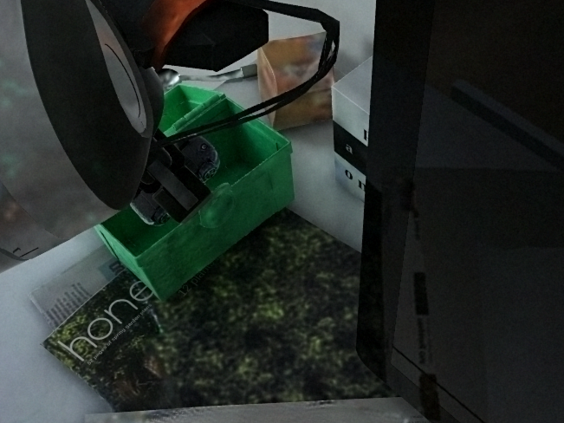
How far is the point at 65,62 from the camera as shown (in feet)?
1.16

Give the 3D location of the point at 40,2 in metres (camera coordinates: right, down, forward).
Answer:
(-0.092, -0.080, 0.366)

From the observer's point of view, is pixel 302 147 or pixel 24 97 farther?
pixel 302 147

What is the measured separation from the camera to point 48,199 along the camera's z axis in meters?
0.36

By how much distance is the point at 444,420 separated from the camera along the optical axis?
1.912ft

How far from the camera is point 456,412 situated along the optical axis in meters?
0.56

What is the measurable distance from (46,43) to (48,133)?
3.4 cm

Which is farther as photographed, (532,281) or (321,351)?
(321,351)

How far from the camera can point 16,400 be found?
662 millimetres

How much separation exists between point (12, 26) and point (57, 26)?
1.6 centimetres

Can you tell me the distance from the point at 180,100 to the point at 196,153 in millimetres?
135

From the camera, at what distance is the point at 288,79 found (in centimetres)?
76.8

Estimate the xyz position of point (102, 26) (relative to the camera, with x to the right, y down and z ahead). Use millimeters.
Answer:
(-75, -77, 400)

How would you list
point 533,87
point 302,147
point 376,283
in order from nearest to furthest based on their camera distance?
1. point 533,87
2. point 376,283
3. point 302,147

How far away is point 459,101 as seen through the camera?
383mm

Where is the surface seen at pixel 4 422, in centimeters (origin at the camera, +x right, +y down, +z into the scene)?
(-18.8, 14.3, 65.3)

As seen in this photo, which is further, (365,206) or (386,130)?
(365,206)

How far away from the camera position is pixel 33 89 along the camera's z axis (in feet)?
1.14

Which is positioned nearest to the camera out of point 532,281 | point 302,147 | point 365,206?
point 532,281

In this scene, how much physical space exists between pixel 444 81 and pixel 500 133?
31 mm

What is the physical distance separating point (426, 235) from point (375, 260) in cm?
6.2

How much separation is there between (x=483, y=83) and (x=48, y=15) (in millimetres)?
168

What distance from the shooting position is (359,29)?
807mm
